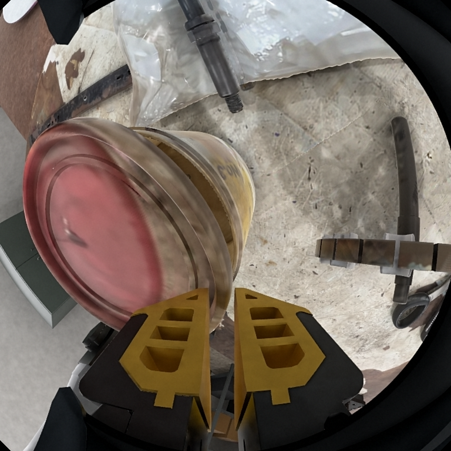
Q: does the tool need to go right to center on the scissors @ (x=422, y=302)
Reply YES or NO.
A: YES
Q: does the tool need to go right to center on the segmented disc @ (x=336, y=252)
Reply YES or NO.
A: YES
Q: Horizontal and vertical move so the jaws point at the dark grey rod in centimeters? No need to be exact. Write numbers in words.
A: left one centimetre; up fourteen centimetres
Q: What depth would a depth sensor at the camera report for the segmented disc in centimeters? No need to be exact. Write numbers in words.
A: eleven centimetres
